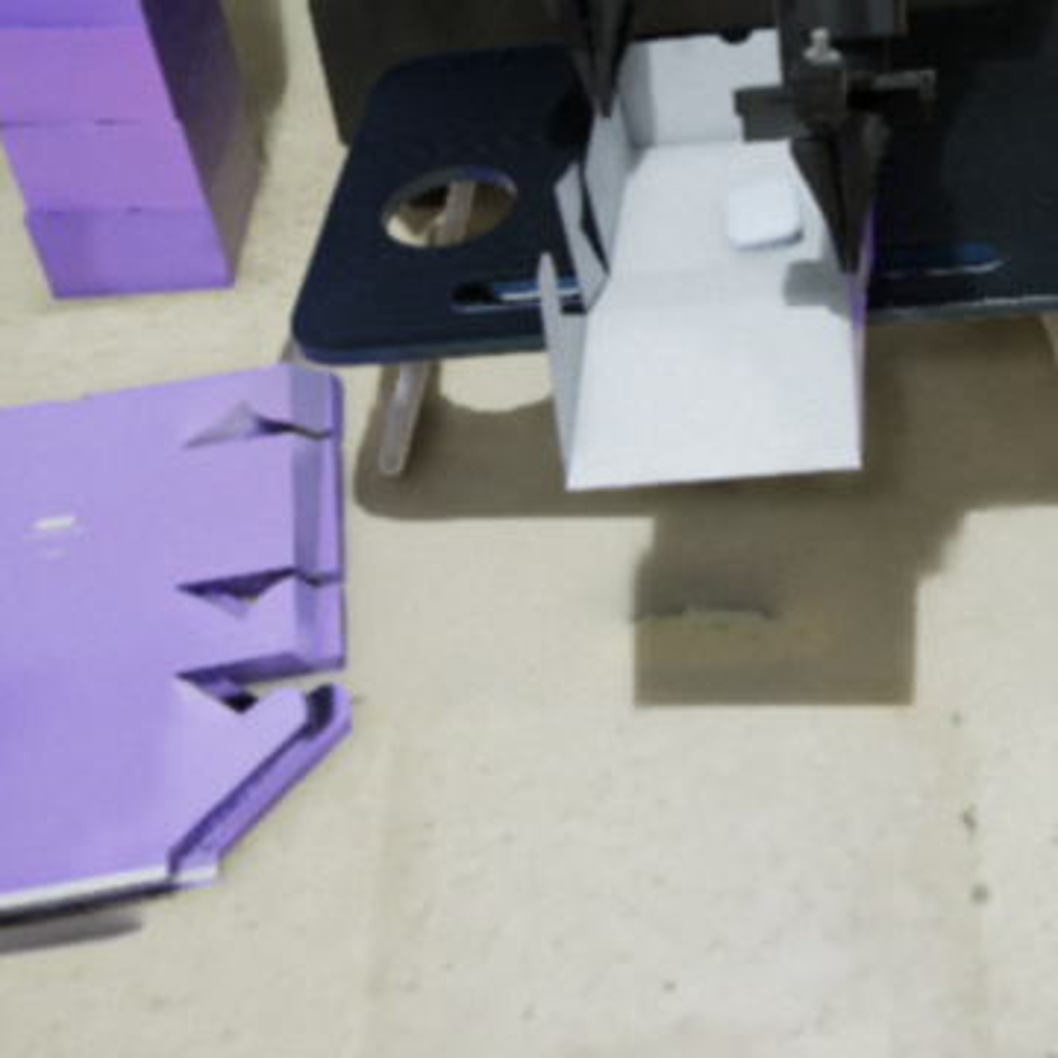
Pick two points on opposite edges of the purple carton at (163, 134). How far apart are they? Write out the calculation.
Physical span ≈ 19.9 cm
Edges: (23, 204), (246, 93)
Span in pixels = √((246 − 23)² + (204 − 93)²) = 249 px
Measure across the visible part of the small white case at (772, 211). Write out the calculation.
Physical span ≈ 4.6 cm
Edges: (726, 223), (799, 205)
Span in pixels = √((799 − 726)² + (223 − 205)²) = 75 px
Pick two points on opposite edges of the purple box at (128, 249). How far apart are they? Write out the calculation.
Physical span ≈ 18.6 cm
Edges: (50, 288), (258, 187)
Span in pixels = √((258 − 50)² + (288 − 187)²) = 231 px
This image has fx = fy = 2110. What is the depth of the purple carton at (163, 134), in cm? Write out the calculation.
Distance = focal length × physical span / span in pixels = 2110 × 19.9 / 249 = 168.6 cm
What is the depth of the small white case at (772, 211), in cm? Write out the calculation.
Distance = focal length × physical span / span in pixels = 2110 × 4.6 / 75 = 129.4 cm
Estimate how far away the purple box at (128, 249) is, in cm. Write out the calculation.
Distance = focal length × physical span / span in pixels = 2110 × 18.6 / 231 = 169.9 cm
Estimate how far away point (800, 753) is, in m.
1.265
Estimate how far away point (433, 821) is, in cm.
123.9
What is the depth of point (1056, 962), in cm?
115.0
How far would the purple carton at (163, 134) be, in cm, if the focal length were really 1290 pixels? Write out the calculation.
Distance = focal length × physical span / span in pixels = 1290 × 19.9 / 249 = 103.1 cm
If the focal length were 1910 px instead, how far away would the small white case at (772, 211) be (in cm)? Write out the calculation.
Distance = focal length × physical span / span in pixels = 1910 × 4.6 / 75 = 117.1 cm
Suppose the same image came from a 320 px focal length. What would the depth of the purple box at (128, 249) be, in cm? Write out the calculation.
Distance = focal length × physical span / span in pixels = 320 × 18.6 / 231 = 25.8 cm
